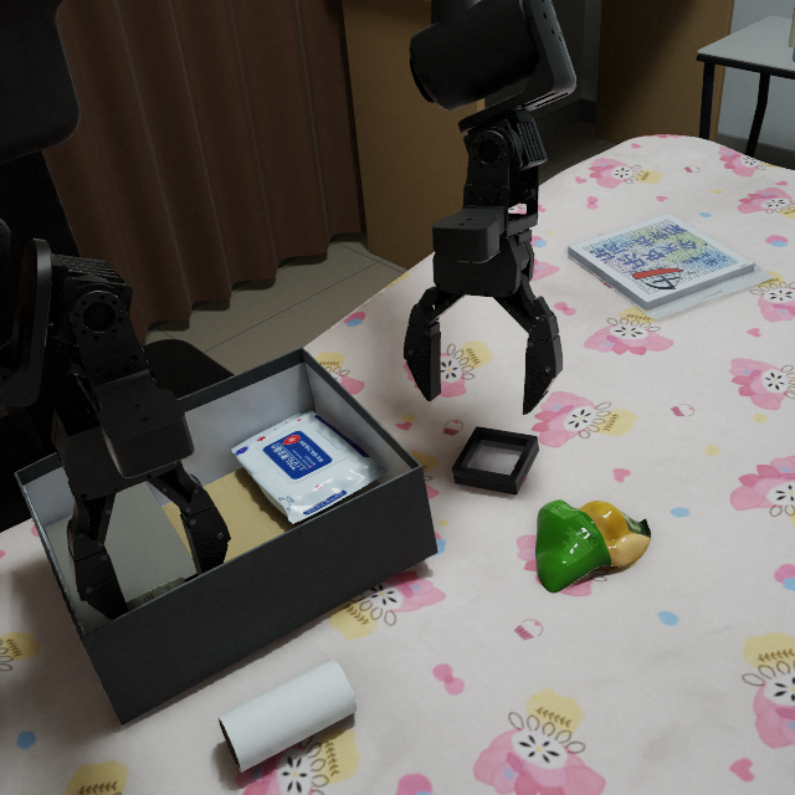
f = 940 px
Tell me how wide the white paper roll is.
(a) 6.5 cm (b) 4.4 cm
(b) 4.4 cm
Length of the white paper roll?
(a) 7.1 cm (b) 16.2 cm (c) 10.7 cm (d) 24.5 cm
(c) 10.7 cm
Need the farther of the dark grey box @ [175, 626] and the white wet wipes pack @ [321, 463] from the camera.
(a) the white wet wipes pack (b) the dark grey box
(a) the white wet wipes pack
the depth at the flat square box @ [642, 268]?
(a) 119.2 cm (b) 55.8 cm (c) 26.1 cm (d) 12.2 cm
(a) 119.2 cm
